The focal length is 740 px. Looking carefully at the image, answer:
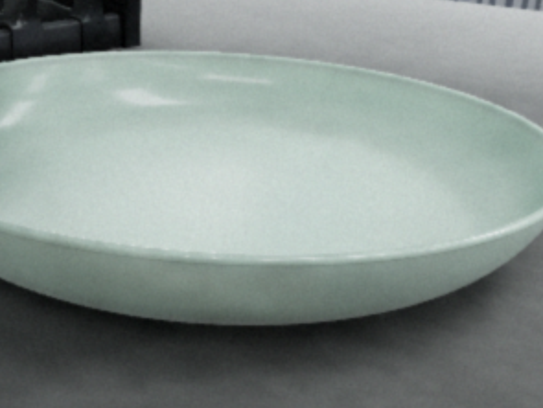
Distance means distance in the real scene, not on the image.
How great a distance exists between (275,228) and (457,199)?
6.8cm

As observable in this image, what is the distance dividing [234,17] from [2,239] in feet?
1.657

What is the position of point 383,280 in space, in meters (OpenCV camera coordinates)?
(0.022, 0.015, 0.143)

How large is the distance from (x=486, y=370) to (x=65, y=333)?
3.51 inches

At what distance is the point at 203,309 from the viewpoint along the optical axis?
144 mm

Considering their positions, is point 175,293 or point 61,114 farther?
point 61,114

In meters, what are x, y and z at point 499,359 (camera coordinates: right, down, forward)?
(0.049, 0.033, 0.160)

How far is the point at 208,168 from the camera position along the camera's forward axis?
248mm

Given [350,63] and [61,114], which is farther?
[350,63]

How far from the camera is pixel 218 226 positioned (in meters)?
0.203

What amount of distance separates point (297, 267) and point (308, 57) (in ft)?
1.158

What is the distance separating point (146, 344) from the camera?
156mm

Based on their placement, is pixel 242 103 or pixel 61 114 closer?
pixel 61 114

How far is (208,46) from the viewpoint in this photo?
18.96 inches

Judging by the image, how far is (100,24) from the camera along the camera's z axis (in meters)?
0.430

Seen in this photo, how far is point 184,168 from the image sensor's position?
24.6 centimetres

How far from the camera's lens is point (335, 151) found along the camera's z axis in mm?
275

